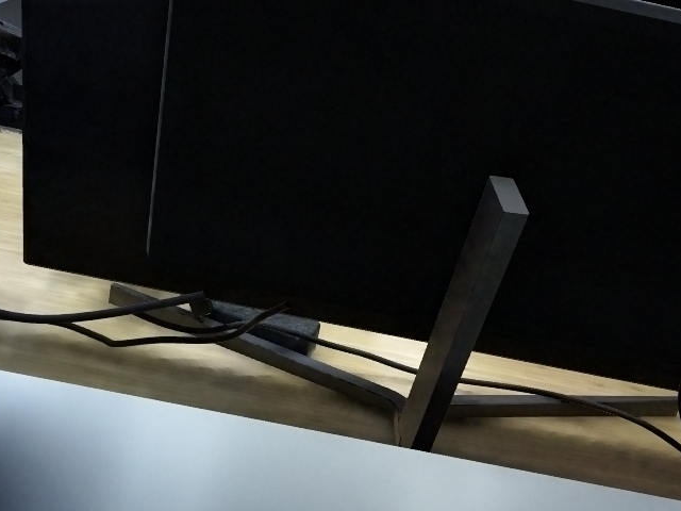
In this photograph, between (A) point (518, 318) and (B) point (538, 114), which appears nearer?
(B) point (538, 114)

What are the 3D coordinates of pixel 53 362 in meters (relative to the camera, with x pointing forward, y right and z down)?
(0.738, -0.251, 0.094)

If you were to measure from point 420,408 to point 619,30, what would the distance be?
31.8cm

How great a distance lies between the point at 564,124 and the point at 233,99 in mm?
234

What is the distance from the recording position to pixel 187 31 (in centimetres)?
57.6

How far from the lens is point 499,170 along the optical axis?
62.5 cm

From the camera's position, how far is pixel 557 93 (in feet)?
1.94

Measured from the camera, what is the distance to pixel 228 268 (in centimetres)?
68.5

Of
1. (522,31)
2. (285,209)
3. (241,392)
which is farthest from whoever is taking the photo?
(241,392)

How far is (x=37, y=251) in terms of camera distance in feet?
2.42

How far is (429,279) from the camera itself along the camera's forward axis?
682mm

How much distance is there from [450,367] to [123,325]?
34.4 cm

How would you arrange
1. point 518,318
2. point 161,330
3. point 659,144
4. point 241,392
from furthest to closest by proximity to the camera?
1. point 161,330
2. point 241,392
3. point 518,318
4. point 659,144

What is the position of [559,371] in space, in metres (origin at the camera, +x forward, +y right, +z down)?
(0.941, 0.239, 0.127)

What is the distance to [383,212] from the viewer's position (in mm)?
649

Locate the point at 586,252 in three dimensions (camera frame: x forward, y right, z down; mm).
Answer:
(662, 190, -2)

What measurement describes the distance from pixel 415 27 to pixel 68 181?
0.32 m

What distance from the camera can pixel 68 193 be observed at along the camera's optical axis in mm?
702

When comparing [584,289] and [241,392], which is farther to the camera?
[241,392]

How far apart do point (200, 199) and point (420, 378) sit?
8.97 inches

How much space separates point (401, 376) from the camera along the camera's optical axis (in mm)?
853

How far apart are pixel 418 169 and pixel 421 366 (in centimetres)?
16.7

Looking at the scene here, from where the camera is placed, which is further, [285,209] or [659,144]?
[285,209]
